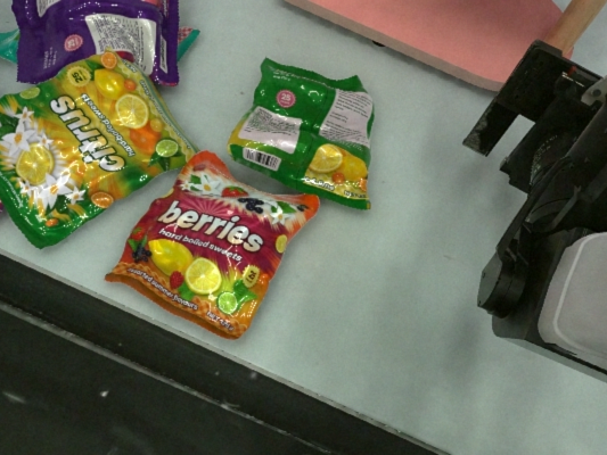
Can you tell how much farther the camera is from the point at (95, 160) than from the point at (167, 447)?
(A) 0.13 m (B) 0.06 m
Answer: B
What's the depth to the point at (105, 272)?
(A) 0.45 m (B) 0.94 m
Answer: A
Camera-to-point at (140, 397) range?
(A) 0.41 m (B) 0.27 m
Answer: A
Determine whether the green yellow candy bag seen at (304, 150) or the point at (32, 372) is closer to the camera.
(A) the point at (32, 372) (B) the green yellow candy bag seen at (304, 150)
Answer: A
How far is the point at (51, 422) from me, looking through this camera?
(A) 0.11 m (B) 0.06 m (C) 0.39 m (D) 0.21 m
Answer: C
